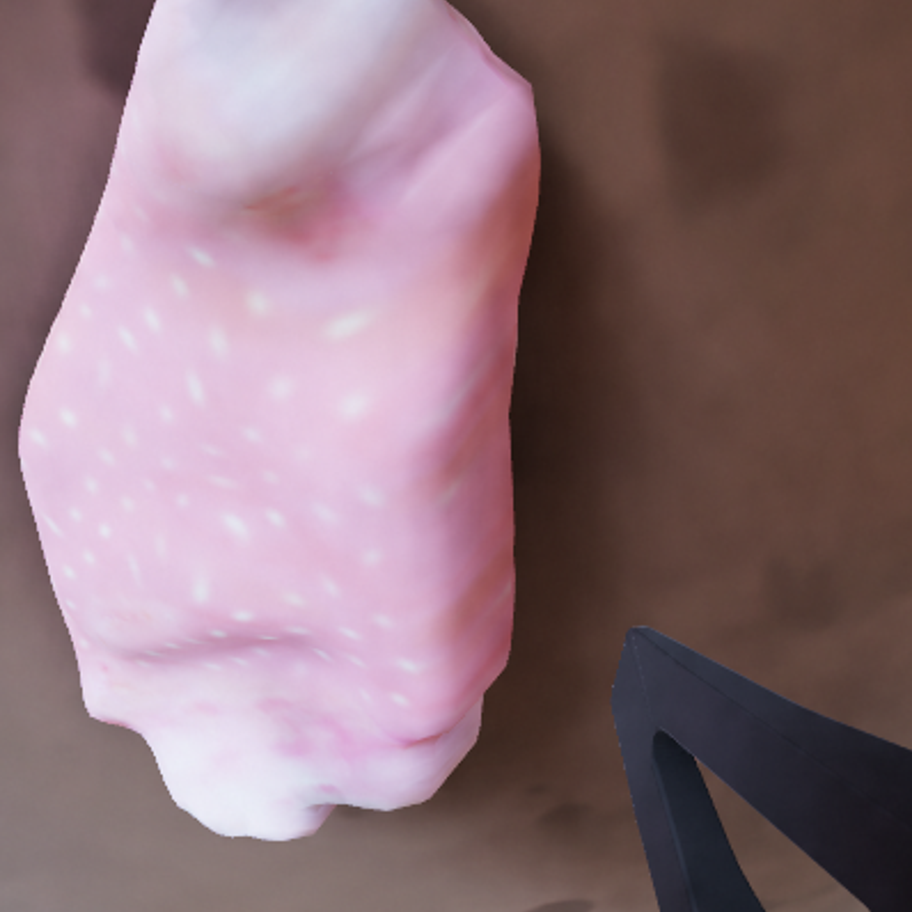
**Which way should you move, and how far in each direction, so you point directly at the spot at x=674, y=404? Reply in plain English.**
Translate 7.7 centimeters right and 1.1 centimeters up.

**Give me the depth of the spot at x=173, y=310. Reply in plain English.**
About 11.6 centimeters from the camera.

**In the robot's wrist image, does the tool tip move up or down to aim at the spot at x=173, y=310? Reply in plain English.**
Up in the wrist-cam view.

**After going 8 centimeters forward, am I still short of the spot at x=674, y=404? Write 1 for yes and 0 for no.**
0

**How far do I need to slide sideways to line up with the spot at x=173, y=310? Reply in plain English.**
I'd say 1.5 centimeters left.

